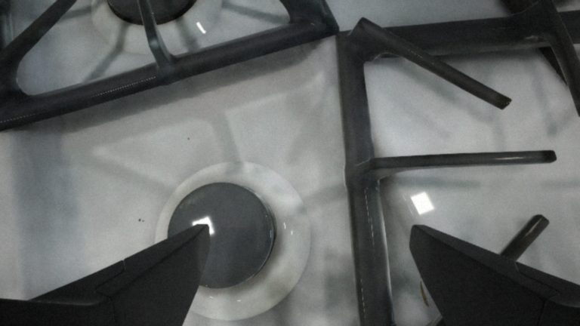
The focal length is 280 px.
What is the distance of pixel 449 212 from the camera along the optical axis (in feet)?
0.591

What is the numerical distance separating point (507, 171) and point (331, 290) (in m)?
0.142

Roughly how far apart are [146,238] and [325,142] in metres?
0.147

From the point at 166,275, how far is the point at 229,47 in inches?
6.88

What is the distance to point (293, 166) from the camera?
214mm

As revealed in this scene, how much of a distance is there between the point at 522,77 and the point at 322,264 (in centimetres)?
20.4

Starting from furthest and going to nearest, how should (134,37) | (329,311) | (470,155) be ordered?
(134,37) > (329,311) > (470,155)

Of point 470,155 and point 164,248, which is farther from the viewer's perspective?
point 470,155

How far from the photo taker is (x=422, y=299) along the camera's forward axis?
0.583 ft

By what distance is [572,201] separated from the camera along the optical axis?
0.183 m

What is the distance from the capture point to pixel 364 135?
18.8 centimetres

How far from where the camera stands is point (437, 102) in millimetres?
204

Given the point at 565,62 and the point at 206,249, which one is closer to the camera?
the point at 206,249

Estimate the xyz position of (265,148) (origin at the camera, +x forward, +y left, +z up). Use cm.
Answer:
(21.8, 1.9, 1.1)

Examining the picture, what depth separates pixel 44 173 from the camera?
0.650ft

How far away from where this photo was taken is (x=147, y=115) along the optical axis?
226 millimetres

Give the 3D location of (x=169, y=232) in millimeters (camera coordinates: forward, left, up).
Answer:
(180, 77, -44)

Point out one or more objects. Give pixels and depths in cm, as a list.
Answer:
- stove grate (353, 44): 20.6 cm
